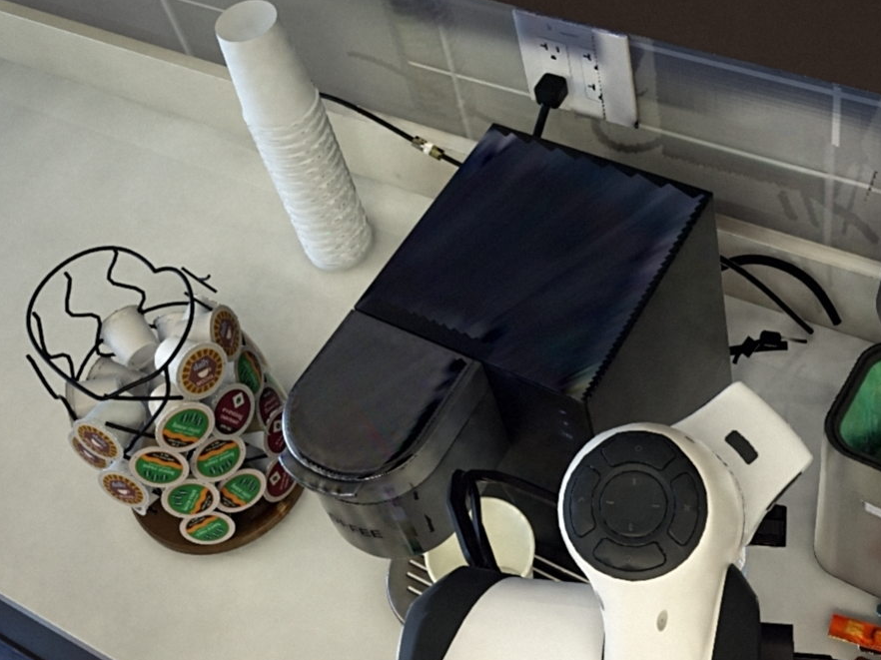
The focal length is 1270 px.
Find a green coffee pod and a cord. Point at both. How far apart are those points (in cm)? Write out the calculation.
Green coffee pod: pixel (191, 426), depth ≈ 106.5 cm
Cord: pixel (773, 263), depth ≈ 118.5 cm
Gap in the image plane ≈ 53.0 cm
Depth gap = 118.5 - 106.5 = 12.0 cm
Straight-line distance = √(gap in the image plane² + depth gap²) = √(53.0² + 12.0²) = 54.3 cm
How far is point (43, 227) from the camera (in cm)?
154.9
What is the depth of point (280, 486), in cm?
120.3
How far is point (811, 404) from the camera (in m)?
1.220
